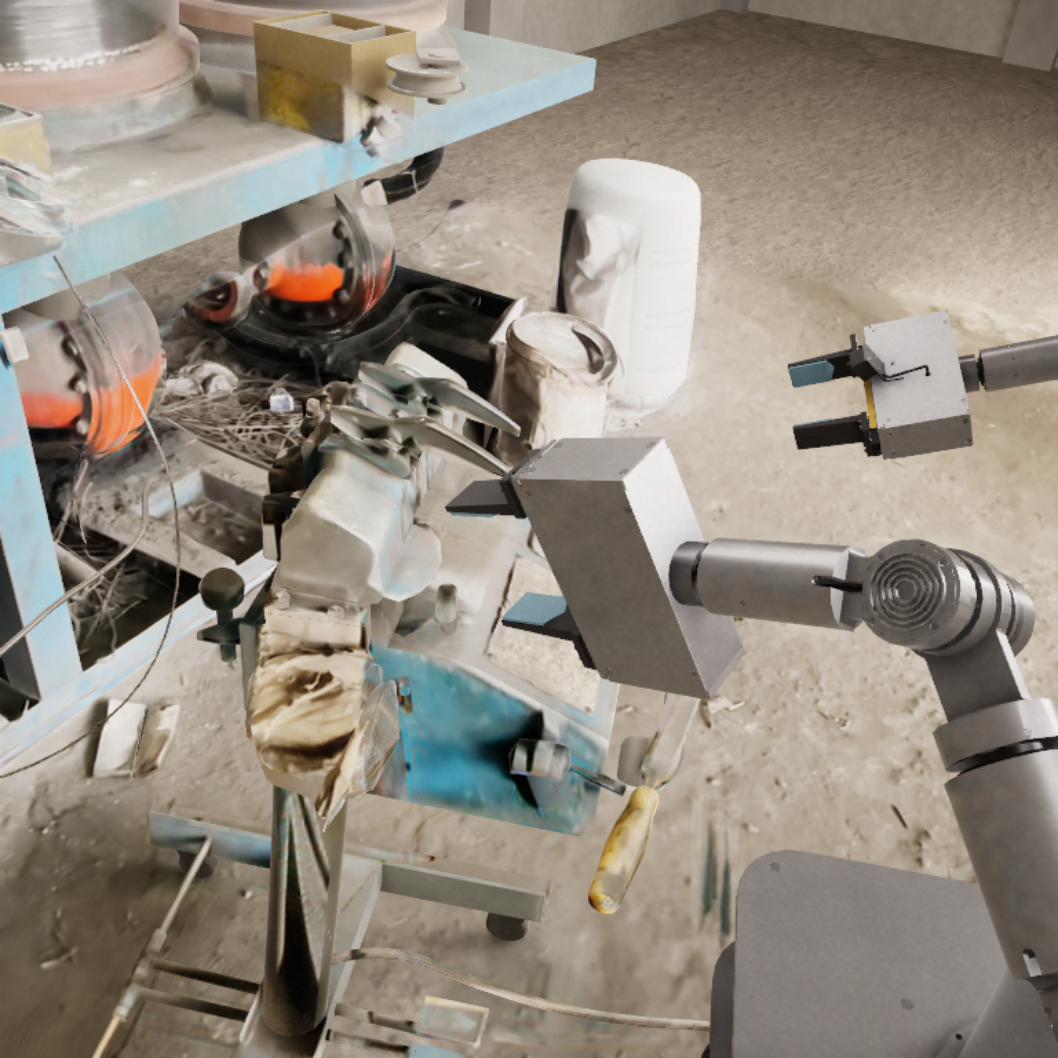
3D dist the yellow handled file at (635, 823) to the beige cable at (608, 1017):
0.687 m.
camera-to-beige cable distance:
1.395 m.
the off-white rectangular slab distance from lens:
1.807 m.
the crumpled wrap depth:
0.777 m.
